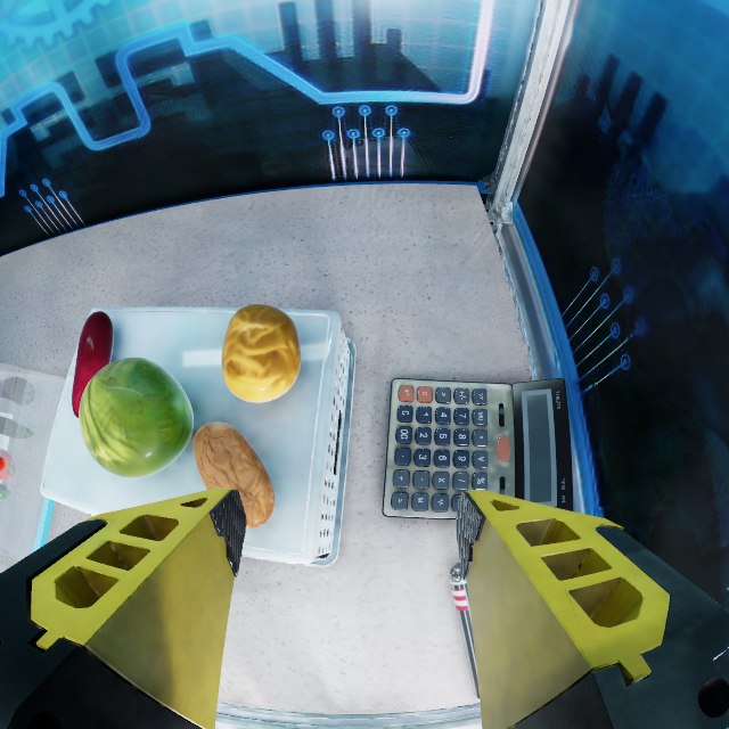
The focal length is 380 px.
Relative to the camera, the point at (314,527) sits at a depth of 27.7 centimeters.
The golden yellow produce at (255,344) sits 27.7 centimeters from the camera.
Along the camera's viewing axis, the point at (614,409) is 34.5 centimeters out.
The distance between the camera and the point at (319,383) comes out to 32.5 centimeters.
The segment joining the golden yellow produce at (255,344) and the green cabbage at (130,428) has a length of 11.5 centimeters.
